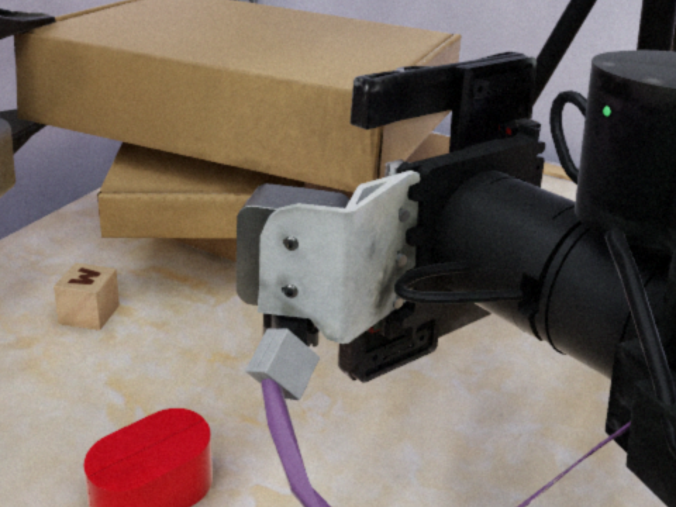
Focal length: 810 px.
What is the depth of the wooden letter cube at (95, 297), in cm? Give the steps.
Actual span ~ 4.5 cm
Endpoints: (53, 291), (119, 301)
Span in the image = sqrt((119 - 53)**2 + (301 - 291)**2) = 67 px
Distance = focal length * actual span / span in the image = 810 * 4.5 / 67 = 54.4 cm
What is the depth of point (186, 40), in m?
0.545
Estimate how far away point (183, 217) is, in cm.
52.0
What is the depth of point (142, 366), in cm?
50.5
